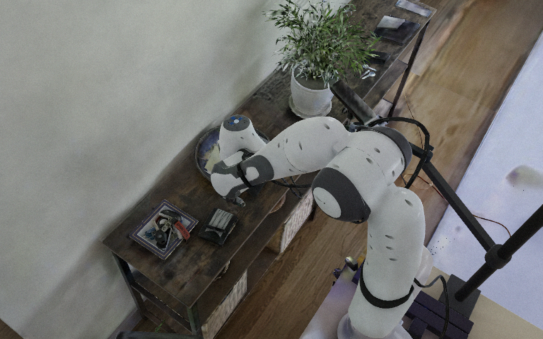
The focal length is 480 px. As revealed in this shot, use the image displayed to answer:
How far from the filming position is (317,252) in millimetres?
2345

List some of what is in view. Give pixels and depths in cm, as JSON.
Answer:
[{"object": "potted plant", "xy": [316, 87], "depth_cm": 171.8}]

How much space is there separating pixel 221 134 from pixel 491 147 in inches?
82.87

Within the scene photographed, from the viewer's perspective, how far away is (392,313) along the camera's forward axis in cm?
100.0

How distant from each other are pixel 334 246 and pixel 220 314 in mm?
731

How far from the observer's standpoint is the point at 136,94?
128.9 centimetres

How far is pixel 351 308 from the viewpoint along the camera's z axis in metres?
1.036

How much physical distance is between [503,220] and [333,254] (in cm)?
93.2

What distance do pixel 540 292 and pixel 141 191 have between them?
6.275 ft

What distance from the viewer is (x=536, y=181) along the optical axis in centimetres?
267.2

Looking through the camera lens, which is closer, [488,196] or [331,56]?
[331,56]

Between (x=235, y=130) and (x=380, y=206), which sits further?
(x=235, y=130)

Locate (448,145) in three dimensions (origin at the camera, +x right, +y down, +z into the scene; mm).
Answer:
(1030, -138, 2799)

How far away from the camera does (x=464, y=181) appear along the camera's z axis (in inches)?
103.99

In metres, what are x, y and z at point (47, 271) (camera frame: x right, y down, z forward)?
(-0.630, 0.287, 1.351)

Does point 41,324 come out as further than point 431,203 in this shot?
No

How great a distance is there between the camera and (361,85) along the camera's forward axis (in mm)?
1962

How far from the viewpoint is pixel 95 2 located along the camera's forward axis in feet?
3.322
